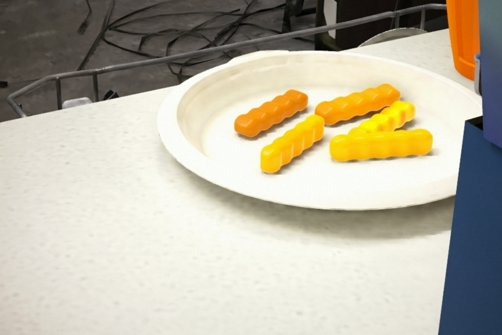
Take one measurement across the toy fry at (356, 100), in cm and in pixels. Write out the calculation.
Physical size ≈ 1.3 cm
Edges: (354, 92), (360, 115)
Size in the image = √((360 − 354)² + (115 − 92)²) = 24 px
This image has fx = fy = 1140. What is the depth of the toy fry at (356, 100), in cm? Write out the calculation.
Depth = focal length × physical size / size in the image = 1140 × 1.3 / 24 = 61.8 cm
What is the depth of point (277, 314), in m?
0.454
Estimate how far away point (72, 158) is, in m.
0.563
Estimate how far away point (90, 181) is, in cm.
54.3
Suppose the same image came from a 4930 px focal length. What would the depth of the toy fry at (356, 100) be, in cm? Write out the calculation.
Depth = focal length × physical size / size in the image = 4930 × 1.3 / 24 = 267.0 cm
